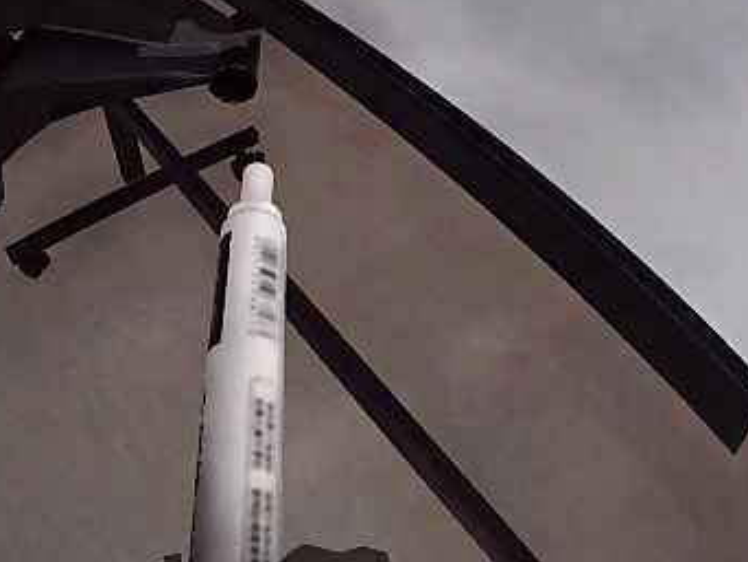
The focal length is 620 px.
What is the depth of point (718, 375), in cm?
22.3
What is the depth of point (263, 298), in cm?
12.2
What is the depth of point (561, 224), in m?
0.273
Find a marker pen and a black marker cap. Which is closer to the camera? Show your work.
Marker pen: pixel (232, 486), depth ~ 9.8 cm
Black marker cap: pixel (241, 75), depth ~ 18.5 cm
Comparison: 9.8 < 18.5
Closer: marker pen
